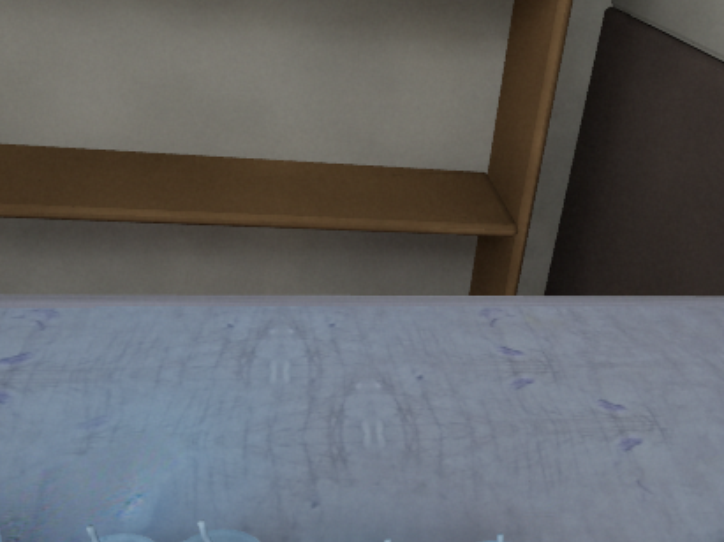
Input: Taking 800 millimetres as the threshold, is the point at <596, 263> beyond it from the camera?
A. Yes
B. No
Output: A
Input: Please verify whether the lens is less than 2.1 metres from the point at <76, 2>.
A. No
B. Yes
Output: B
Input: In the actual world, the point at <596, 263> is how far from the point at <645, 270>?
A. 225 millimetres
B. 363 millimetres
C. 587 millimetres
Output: A
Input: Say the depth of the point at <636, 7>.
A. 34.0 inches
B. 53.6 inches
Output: B
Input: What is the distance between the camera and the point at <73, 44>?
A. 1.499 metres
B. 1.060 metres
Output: A
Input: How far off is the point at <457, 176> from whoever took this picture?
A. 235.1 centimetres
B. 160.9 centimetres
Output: B
